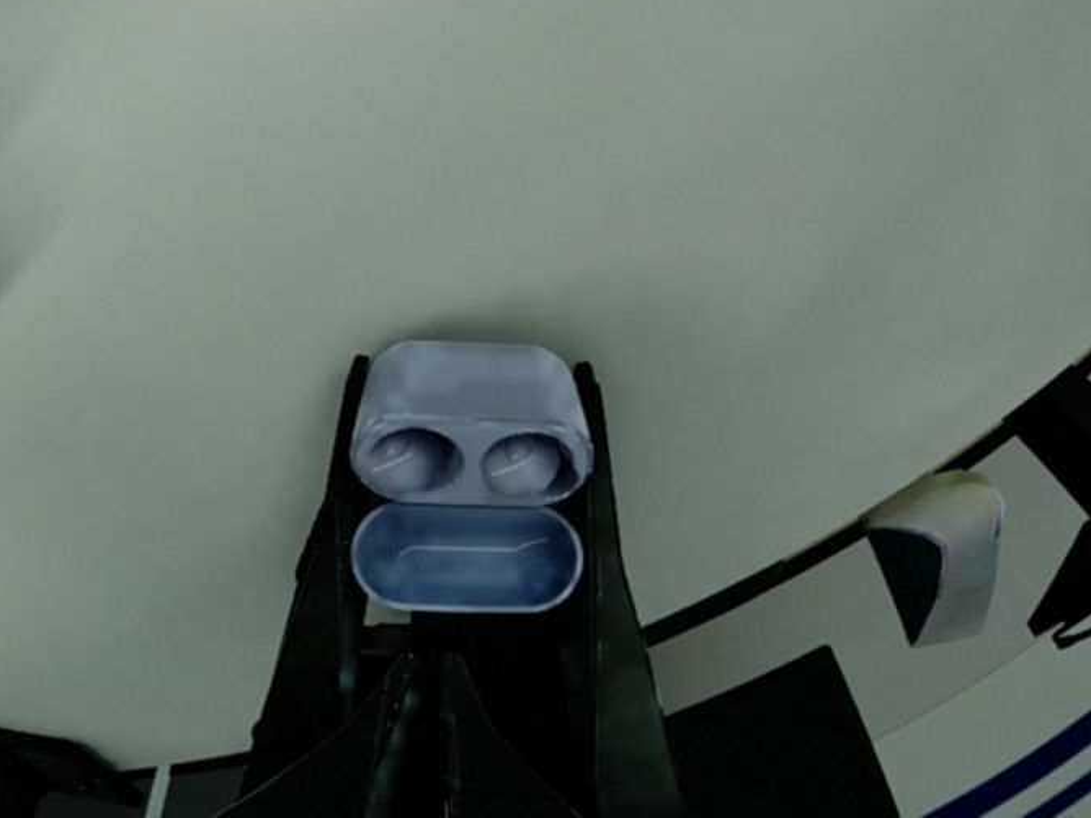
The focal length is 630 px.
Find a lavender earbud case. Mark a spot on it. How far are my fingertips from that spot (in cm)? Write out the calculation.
Where the fingertips would meet: at (427, 646), depth ≈ 10.9 cm
Lavender earbud case: at (445, 549), depth ≈ 12.9 cm
Forward = object depth - fingertip depth = 12.9 - 10.9 = 2.0 cm
Right of the fingertips ≈ 0.3 cm
Down from the fingertips ≈ -1.3 cm
Distance = √(forward² + right² + down²) = √(2.0² + 0.3² + (-1.3)²) = 2.4 cm
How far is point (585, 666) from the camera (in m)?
0.12
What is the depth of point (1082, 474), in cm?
27.9
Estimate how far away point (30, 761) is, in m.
0.27
